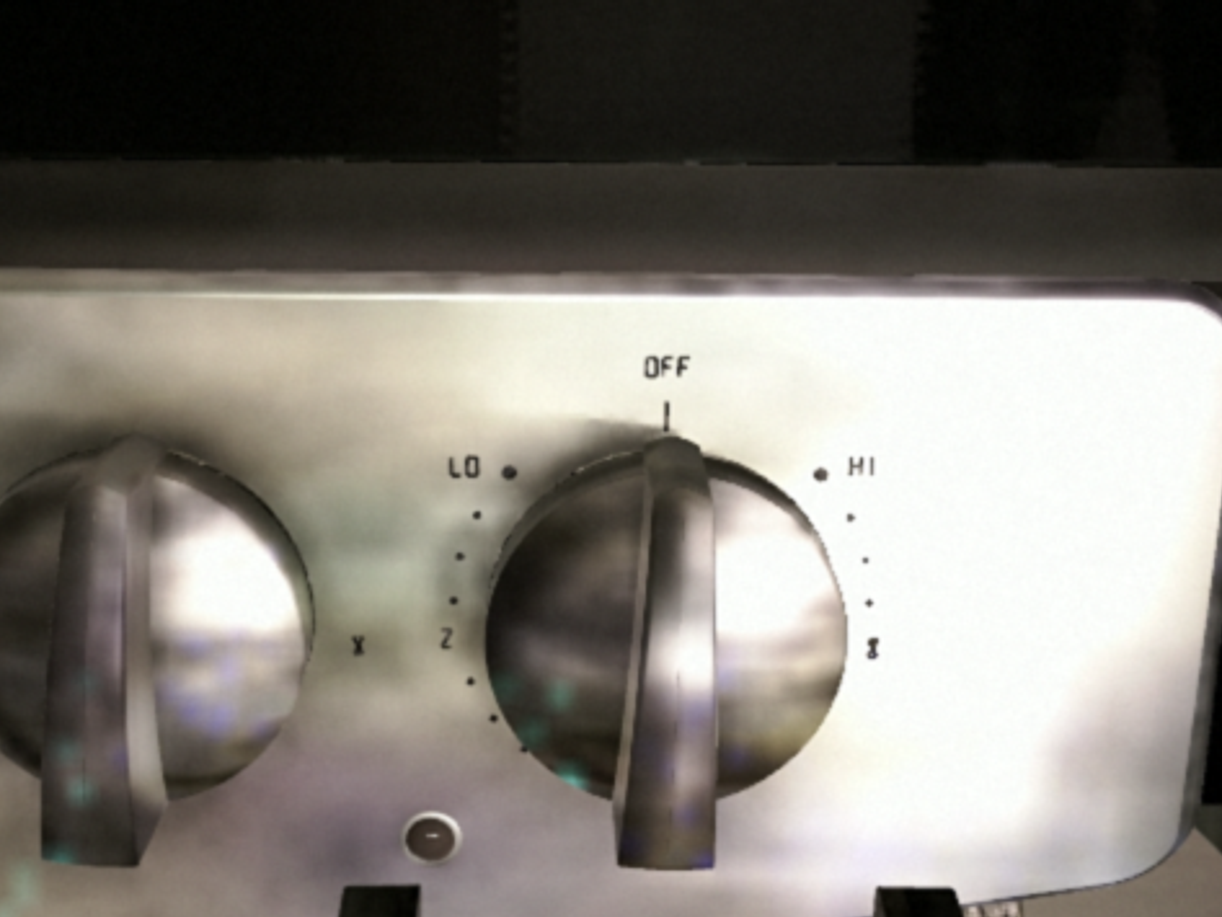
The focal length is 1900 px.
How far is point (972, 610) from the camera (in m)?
0.279
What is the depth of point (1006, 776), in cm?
28.8
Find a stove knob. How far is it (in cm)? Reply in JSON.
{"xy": [107, 621], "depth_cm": 24.2}
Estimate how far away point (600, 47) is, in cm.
27.2
